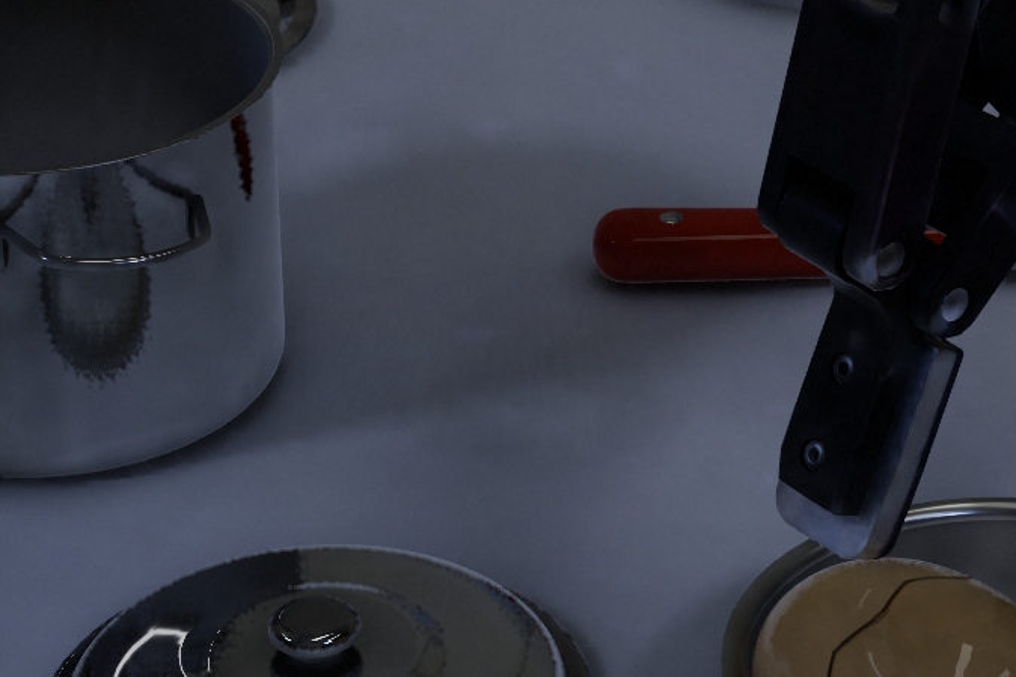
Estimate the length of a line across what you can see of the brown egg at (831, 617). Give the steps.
True size ≈ 3.3 cm
Edges: (752, 672), (916, 560)
Apparent size = √((916 − 752)² + (672 − 560)²) = 199 px
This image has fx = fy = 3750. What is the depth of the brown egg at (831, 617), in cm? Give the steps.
Depth = focal length × true size / apparent size = 3750 × 3.3 / 199 = 62.2 cm
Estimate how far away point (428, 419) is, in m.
0.735
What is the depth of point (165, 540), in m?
0.694
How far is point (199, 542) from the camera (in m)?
0.694
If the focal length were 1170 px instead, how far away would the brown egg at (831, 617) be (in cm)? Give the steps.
Depth = focal length × true size / apparent size = 1170 × 3.3 / 199 = 19.4 cm
